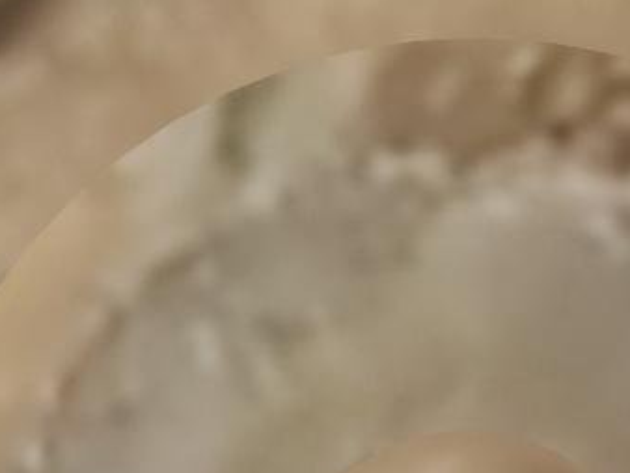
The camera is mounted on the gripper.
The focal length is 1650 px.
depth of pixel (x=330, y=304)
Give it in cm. 11.1 cm
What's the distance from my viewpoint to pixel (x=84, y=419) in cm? 11.0 cm
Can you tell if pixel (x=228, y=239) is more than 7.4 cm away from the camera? yes
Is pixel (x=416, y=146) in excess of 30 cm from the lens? no
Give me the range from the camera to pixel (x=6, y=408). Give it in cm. 11.0 cm
